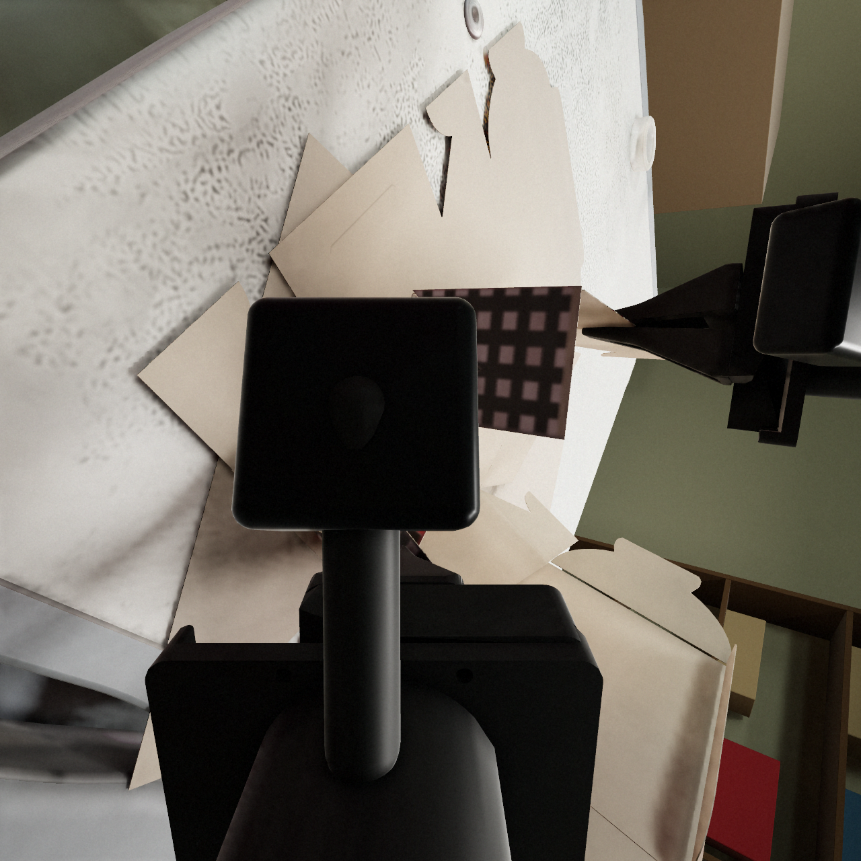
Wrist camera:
side-to-side offset of the irregular beige sheet at (351, 251) from fingertips
0.029 meters left
How far should I advance the hand so its fingertips are level with the irregular beige sheet at (351, 251)?
around 0.083 meters
Is the gap between the fingertips and point (634, 659) smaller than 0.1 meters? Reply YES or NO.
NO
